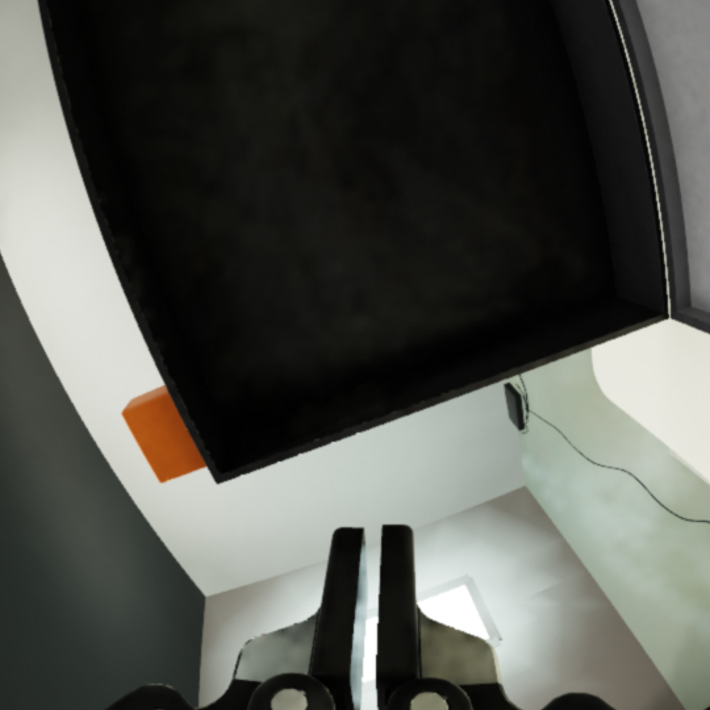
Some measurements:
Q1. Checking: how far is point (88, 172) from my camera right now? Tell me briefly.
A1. Depth: 4.4 in.

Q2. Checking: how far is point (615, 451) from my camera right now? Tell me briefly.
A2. Depth: 67.2 in.

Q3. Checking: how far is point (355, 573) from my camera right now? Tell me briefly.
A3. Depth: 3.1 in.

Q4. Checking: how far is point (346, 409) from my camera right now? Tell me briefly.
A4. Depth: 6.2 in.

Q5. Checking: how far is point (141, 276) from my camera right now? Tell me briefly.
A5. Depth: 5.3 in.

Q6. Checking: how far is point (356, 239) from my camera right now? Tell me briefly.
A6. Depth: 6.2 in.

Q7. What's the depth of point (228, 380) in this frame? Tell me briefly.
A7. Roughly 6.5 in from the viewpoint.

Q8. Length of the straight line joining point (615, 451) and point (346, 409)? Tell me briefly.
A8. Best guess: 75.3 in.

